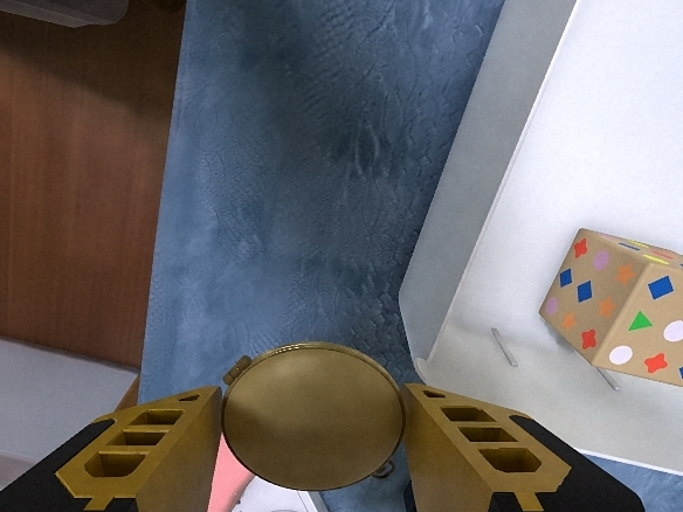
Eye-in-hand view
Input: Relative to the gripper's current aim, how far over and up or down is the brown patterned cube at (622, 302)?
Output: Right by 14.3 cm, then up by 0.2 cm.
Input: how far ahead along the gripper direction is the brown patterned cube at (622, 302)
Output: 6.3 cm.
